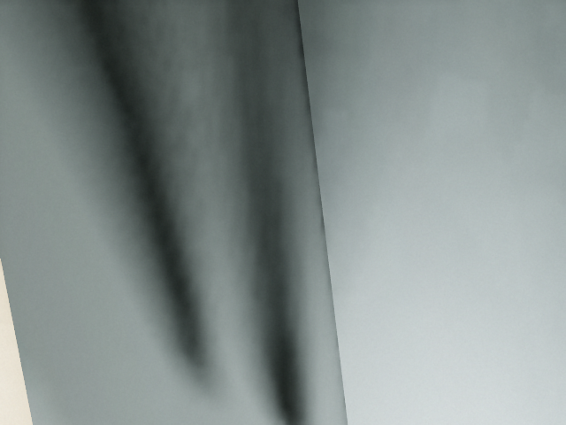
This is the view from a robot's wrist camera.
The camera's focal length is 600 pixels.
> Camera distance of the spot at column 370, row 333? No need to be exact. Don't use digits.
eight centimetres
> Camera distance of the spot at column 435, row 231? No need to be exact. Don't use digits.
seven centimetres
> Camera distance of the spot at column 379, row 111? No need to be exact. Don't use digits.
seven centimetres
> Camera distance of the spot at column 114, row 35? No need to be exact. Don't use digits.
eight centimetres
